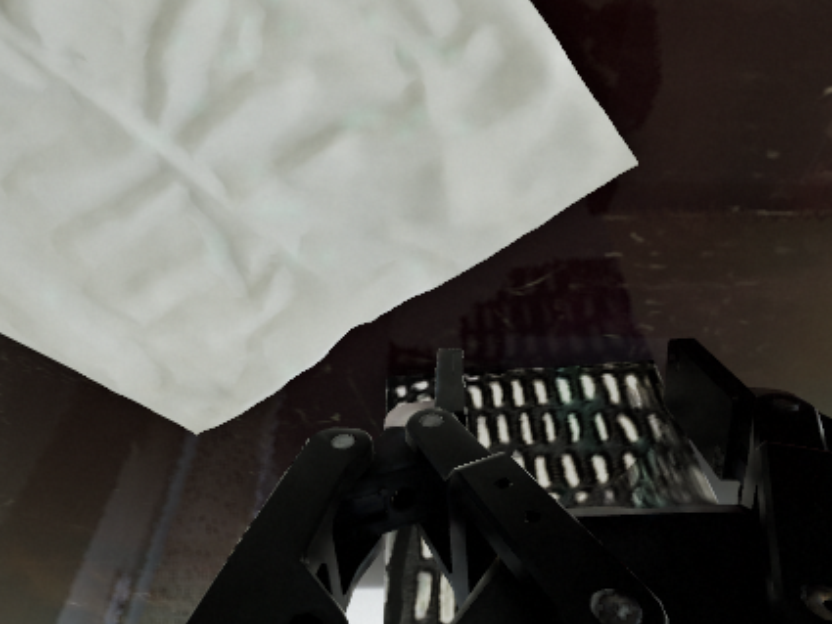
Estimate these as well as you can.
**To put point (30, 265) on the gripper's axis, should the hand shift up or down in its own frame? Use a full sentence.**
To aim directly at point (30, 265), the end effector must shift, in its own frame, up.

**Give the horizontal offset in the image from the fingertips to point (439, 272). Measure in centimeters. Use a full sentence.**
With respect to the gripper tips, the lateral displacement of point (439, 272) is 3.7 cm left.

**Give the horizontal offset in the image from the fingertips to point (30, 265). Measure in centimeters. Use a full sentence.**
With respect to the gripper tips, the lateral displacement of point (30, 265) is 17.1 cm left.

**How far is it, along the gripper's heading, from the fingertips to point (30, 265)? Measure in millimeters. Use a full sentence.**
Projected onto the approach axis, the distance from the fingertips to point (30, 265) comes to 21 mm.

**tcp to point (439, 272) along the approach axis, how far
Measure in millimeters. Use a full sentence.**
The axial distance from the jaws to point (439, 272) is 28 mm.

